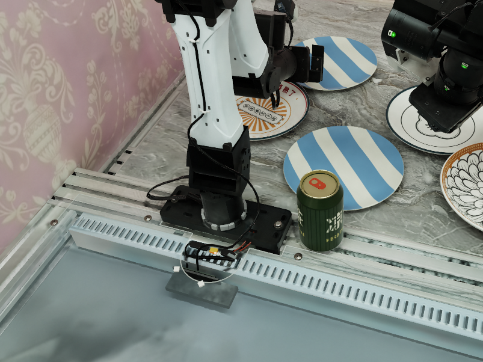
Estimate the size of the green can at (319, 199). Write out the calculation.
True size ≈ 12.3 cm
Edges: (319, 169), (319, 251)
Size in pixels = 251 - 169 = 82 px
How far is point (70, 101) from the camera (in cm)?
94.8
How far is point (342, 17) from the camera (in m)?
1.332
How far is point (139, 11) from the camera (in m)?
1.090
